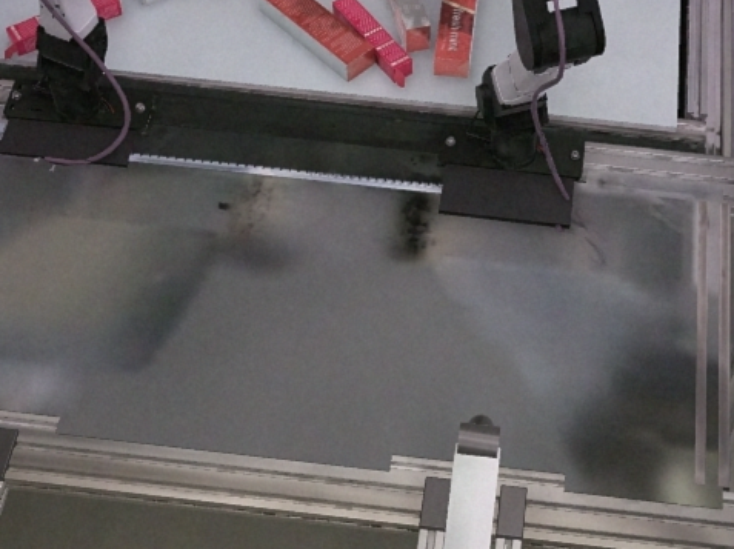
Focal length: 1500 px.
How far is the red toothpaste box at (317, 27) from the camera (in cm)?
218.2
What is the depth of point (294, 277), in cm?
194.8
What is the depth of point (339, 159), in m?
2.073
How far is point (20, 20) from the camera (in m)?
2.214
